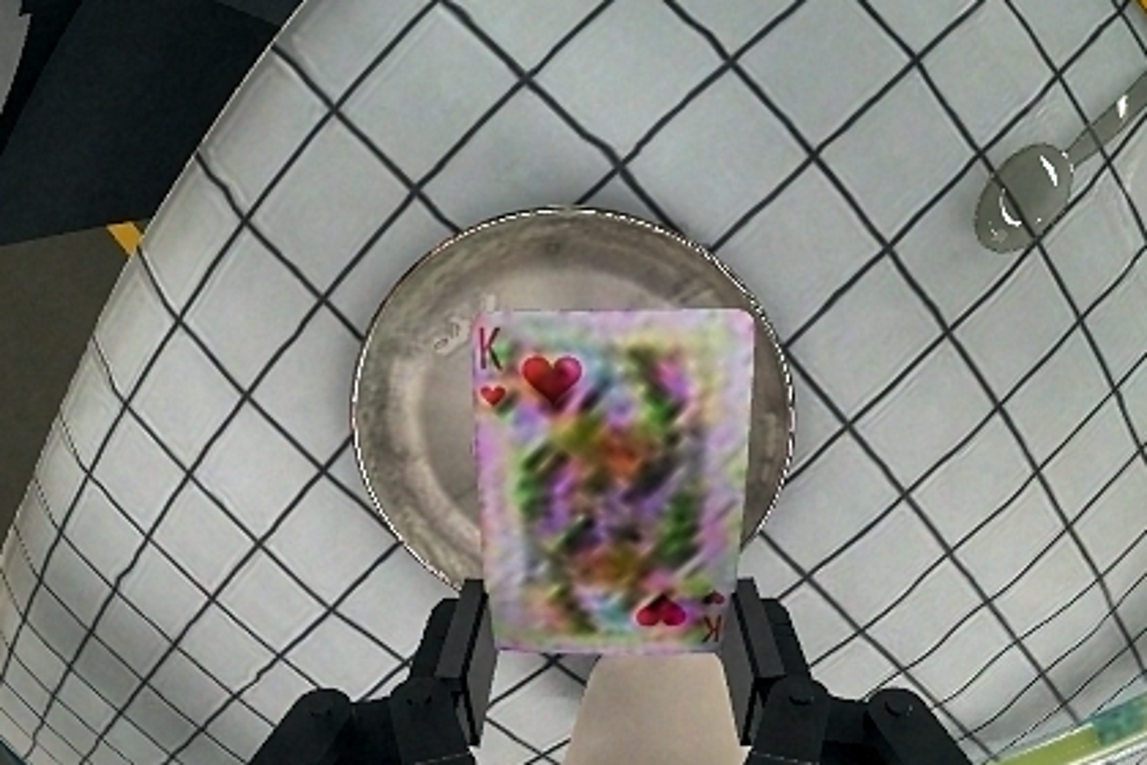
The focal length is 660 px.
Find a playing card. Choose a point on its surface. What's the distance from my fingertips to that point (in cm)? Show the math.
Where the fingertips would meet: at (609, 616), depth ≈ 15.2 cm
Playing card: at (569, 550), depth ≈ 13.9 cm
Ahead = object depth - fingertip depth = 13.9 - 15.2 = -1.3 cm
Right of the fingertips ≈ -0.9 cm
Down from the fingertips ≈ -2.1 cm
Total distance = sqrt(ahead^2 + right^2 + down^2) = sqrt((-1.3)^2 + (-0.9)^2 + (-2.1)^2) = 2.6 cm
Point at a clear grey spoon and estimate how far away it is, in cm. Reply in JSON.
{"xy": [1036, 203], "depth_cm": 18.8}
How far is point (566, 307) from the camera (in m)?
0.198
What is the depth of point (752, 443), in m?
0.206
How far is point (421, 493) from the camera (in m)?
0.212
